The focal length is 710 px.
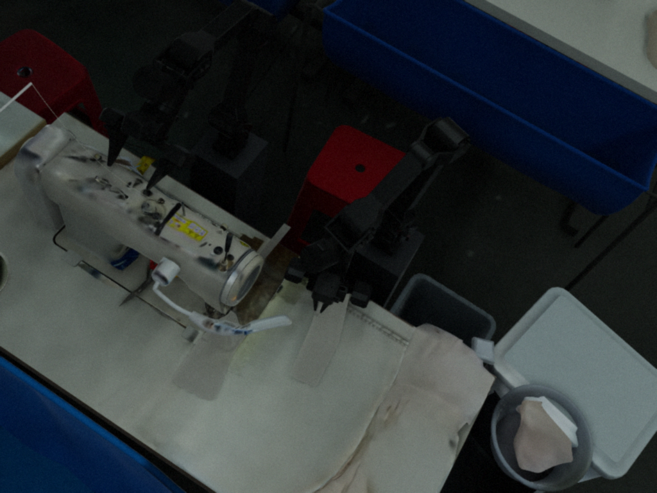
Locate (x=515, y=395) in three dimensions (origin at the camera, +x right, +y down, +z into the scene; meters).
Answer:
(0.451, 0.360, 1.719)

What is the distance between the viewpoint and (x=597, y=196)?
2.095m

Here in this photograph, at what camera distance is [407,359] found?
157.3 centimetres

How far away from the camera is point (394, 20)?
7.834 ft

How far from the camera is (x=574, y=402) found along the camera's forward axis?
1.744 m

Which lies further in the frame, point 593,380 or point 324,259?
point 593,380

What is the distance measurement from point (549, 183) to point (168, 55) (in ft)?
4.330

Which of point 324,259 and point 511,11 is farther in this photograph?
point 511,11

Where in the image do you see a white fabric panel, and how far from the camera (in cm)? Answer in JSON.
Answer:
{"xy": [313, 370], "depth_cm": 153.2}

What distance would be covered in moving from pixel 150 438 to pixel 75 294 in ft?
1.170

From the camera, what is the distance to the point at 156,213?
4.518 ft

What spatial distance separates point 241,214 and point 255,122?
0.937 metres

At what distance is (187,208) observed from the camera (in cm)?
141.8

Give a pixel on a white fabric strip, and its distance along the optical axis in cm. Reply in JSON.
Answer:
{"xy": [266, 252], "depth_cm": 165.0}

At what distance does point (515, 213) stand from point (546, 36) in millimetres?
800

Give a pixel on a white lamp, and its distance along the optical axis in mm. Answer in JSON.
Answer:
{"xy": [159, 273], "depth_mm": 1342}

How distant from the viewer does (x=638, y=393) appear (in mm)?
1783

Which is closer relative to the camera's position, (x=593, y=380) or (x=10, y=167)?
(x=10, y=167)

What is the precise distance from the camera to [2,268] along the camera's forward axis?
4.047 feet

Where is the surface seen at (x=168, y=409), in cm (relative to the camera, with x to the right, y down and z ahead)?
(-32.5, 33.1, 144.5)
